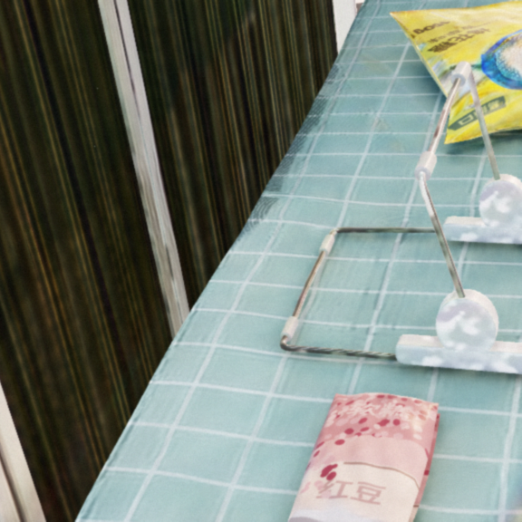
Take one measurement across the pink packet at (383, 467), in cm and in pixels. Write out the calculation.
Real span ≈ 6.2 cm
Endpoints: (312, 450), (427, 478)
Span in the image = √((427 - 312)² + (478 - 450)²) = 118 px
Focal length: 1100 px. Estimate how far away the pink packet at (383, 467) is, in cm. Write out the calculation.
Depth = focal length × real span / span in the image = 1100 × 6.2 / 118 = 57.8 cm
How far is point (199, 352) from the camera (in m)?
0.708
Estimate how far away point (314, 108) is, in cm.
100.2
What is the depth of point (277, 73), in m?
1.627
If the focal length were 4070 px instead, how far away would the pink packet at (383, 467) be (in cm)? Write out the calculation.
Depth = focal length × real span / span in the image = 4070 × 6.2 / 118 = 213.8 cm
